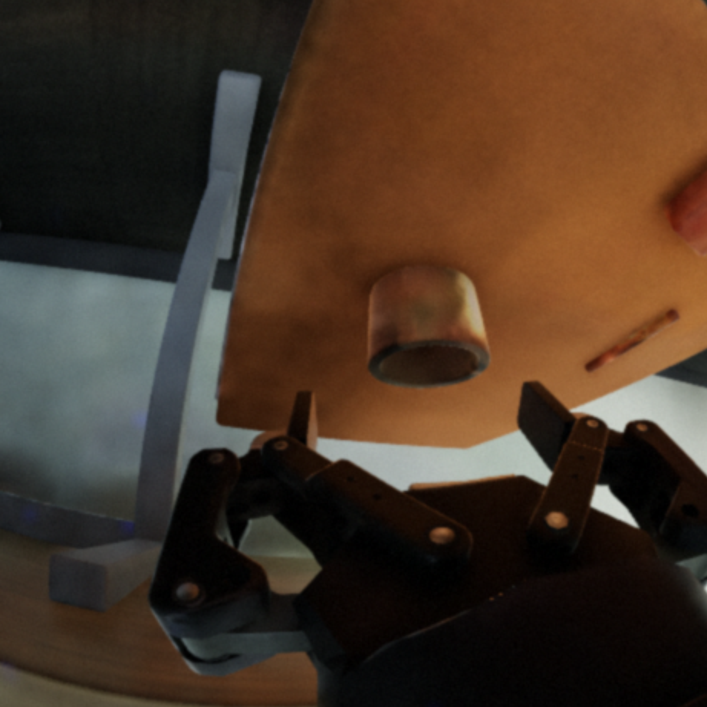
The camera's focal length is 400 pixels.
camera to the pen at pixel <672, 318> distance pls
~21.6 centimeters.
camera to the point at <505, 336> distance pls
~26.2 centimeters.
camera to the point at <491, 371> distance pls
~32.1 centimeters.
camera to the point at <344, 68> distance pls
~10.1 centimeters.
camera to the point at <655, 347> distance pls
~27.3 centimeters.
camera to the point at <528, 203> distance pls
~15.0 centimeters.
